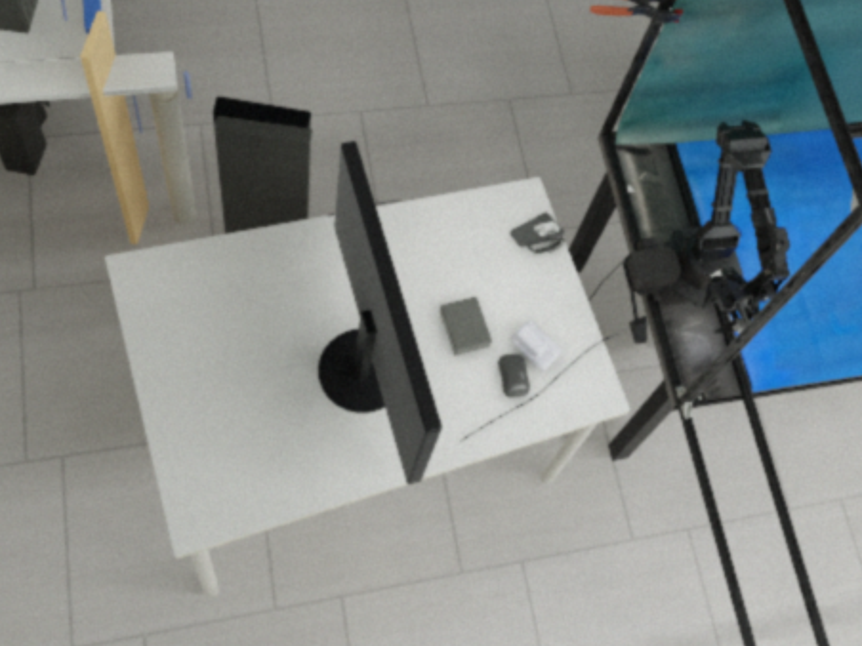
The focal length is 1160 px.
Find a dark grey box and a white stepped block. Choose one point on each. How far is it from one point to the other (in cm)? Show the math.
Dark grey box: at (468, 311), depth ≈ 271.5 cm
White stepped block: at (542, 353), depth ≈ 269.8 cm
Difference across the image ≈ 19.9 cm
Depth difference = 271.5 − 269.8 = 1.7 cm
Total distance = √(difference across the image² + depth difference²) = √(19.9² + 1.7²) = 20.0 cm
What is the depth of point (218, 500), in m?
2.448
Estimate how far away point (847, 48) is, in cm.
287.4
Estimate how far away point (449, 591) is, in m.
3.160
